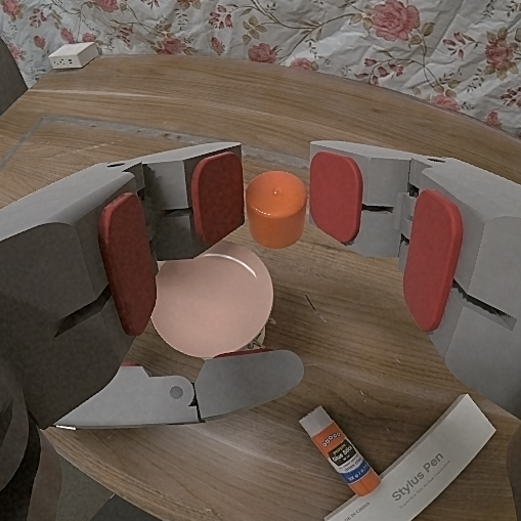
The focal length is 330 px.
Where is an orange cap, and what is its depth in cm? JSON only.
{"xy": [278, 214], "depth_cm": 13.0}
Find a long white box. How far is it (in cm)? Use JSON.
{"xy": [469, 430], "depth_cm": 25.2}
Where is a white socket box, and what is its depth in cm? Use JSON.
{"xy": [58, 61], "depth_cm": 65.0}
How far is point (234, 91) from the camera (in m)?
0.545
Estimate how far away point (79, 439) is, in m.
0.267
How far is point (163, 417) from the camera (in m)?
0.122
